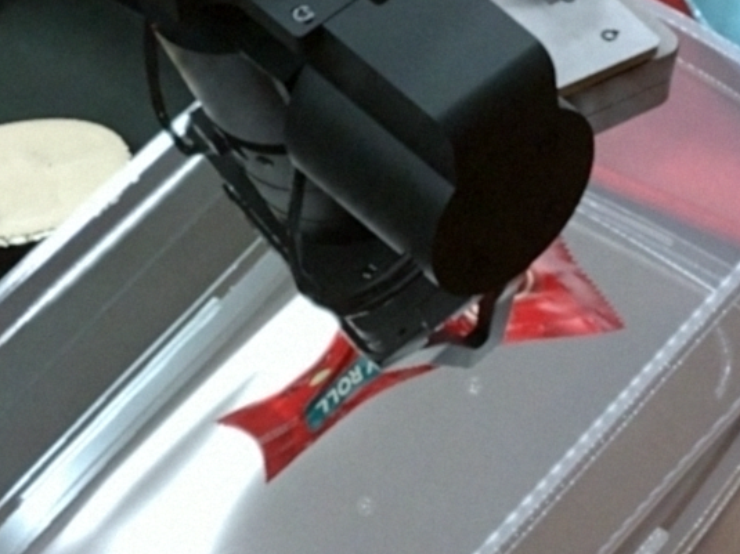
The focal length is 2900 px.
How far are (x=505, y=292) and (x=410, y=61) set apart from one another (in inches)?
7.42

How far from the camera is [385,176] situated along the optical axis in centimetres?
72.5

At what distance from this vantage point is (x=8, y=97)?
3.587 feet

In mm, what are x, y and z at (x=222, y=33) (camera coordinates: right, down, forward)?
(-38, -63, 752)

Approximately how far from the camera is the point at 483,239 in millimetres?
734

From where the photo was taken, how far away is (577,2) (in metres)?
0.86

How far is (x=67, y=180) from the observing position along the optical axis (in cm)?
104.1

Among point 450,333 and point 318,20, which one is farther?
point 450,333

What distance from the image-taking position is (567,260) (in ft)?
3.14

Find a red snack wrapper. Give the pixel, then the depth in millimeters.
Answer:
[327,381], 917 millimeters

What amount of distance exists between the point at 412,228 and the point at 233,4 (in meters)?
0.08

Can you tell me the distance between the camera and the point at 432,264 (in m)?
0.72

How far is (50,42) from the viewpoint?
1.11 m

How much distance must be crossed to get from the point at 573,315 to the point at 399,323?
5.09 inches

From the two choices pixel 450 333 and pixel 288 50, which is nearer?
pixel 288 50

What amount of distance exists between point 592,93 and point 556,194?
110 mm

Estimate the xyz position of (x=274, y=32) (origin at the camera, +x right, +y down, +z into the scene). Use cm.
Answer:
(-2.4, -6.1, 72.7)
